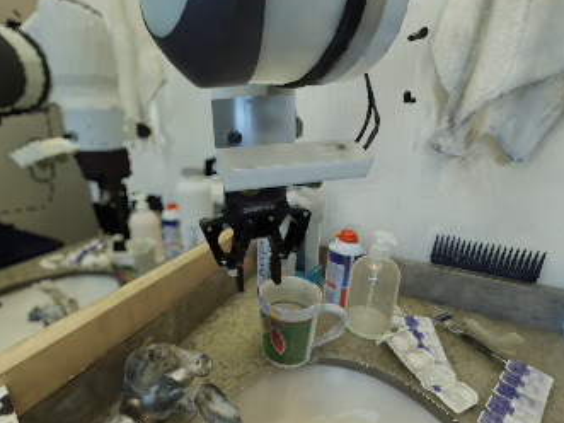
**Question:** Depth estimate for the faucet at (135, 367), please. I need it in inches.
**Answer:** about 10.6 inches

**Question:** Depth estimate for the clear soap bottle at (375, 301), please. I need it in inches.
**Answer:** about 17.6 inches

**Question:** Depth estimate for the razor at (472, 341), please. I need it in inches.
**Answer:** about 18.6 inches

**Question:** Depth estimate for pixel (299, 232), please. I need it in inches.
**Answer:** about 14.1 inches

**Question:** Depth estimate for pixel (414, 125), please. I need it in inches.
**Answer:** about 21.7 inches

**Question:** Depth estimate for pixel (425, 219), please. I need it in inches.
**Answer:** about 22.8 inches

